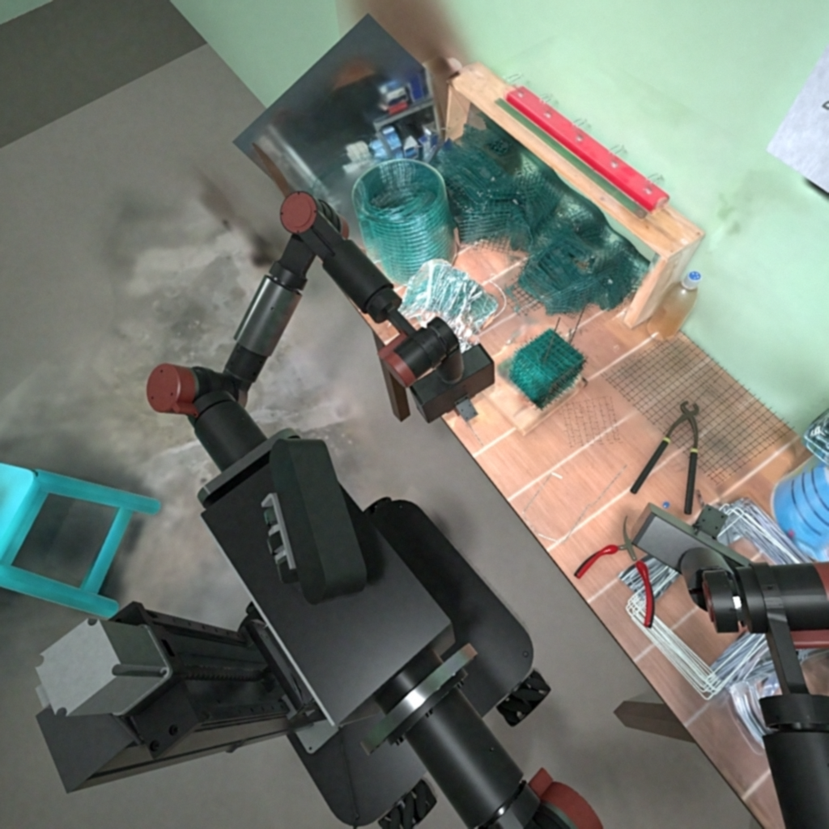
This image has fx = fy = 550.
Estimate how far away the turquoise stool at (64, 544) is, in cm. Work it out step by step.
Actual size ≈ 34.2 cm
Opposite edges: (50, 601), (81, 480)
Apparent size = √((81 − 50)² + (601 − 480)²) = 125 px
Distance = focal length × actual size / apparent size = 550 × 34.2 / 125 = 150.5 cm
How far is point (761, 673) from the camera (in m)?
0.875
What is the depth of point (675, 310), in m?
1.086
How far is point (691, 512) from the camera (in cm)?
100.0
